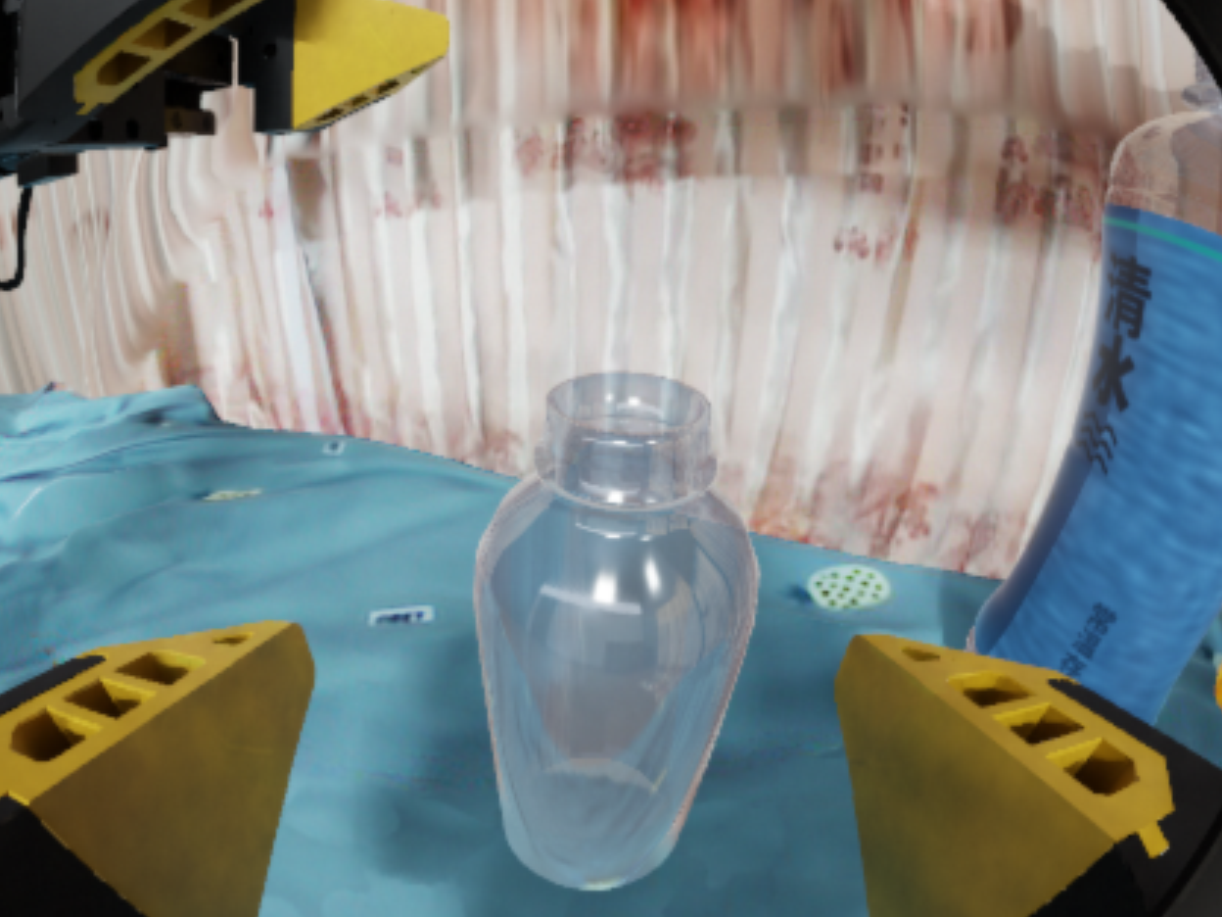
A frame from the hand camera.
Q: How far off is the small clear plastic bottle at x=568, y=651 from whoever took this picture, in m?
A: Roughly 0.081 m
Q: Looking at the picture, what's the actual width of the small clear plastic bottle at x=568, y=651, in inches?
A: Roughly 1.8 in
